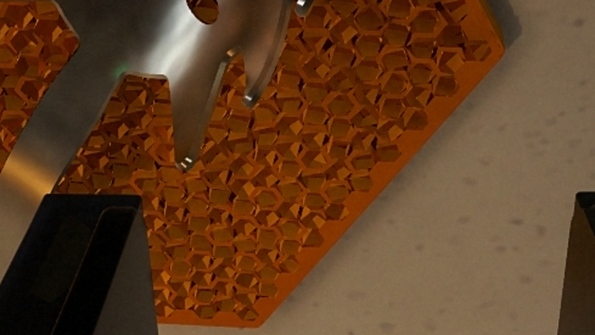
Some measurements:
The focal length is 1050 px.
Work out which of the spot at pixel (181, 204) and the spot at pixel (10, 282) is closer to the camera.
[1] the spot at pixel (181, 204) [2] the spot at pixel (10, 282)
2
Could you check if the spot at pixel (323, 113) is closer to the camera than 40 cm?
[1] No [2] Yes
2
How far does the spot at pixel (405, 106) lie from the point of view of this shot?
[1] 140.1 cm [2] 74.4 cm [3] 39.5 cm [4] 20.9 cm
4
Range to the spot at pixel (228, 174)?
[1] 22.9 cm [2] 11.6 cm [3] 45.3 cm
1
